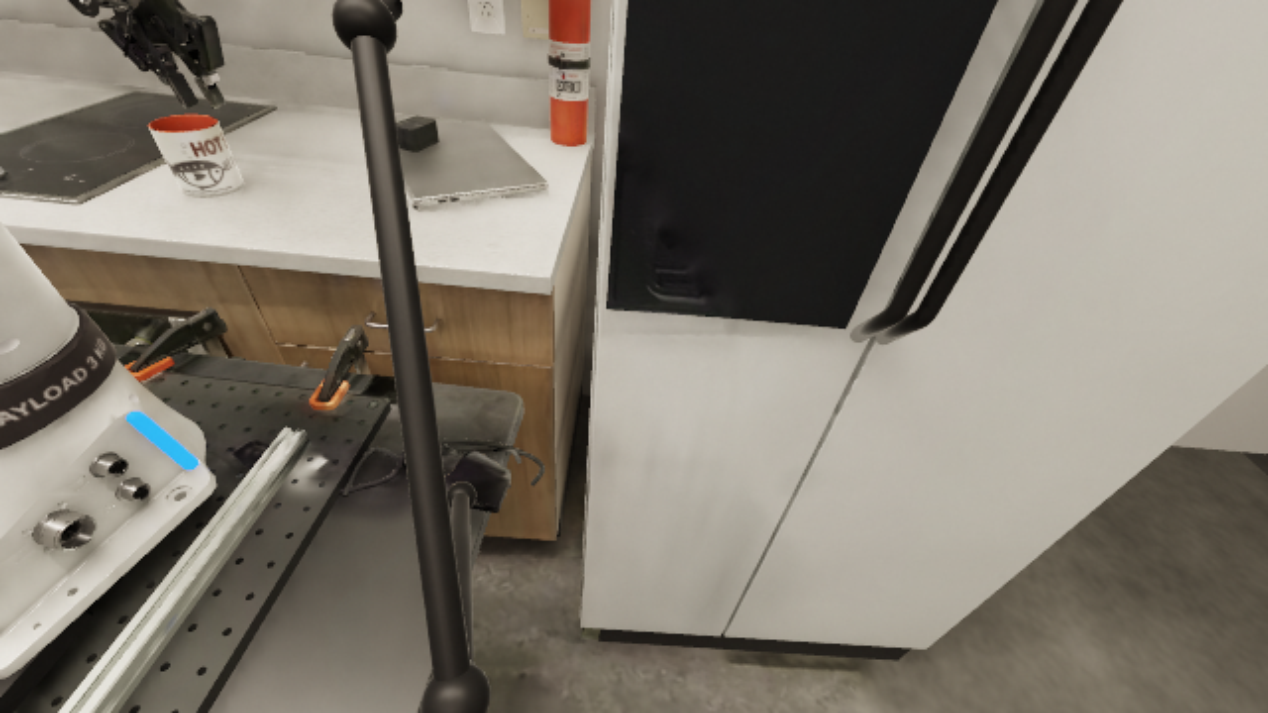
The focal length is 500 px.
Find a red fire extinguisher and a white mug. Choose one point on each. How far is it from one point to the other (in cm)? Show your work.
Red fire extinguisher: pixel (563, 98), depth ≈ 102.8 cm
White mug: pixel (209, 169), depth ≈ 75.4 cm
Difference across the image ≈ 55.2 cm
Depth difference = 102.8 - 75.4 = 27.4 cm
Distance = √(difference across the image² + depth difference²) = √(55.2² + 27.4²) = 61.6 cm
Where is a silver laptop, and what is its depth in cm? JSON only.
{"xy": [450, 163], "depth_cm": 90.9}
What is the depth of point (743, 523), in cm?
79.6
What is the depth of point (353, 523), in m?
0.450
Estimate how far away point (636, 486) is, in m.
0.740
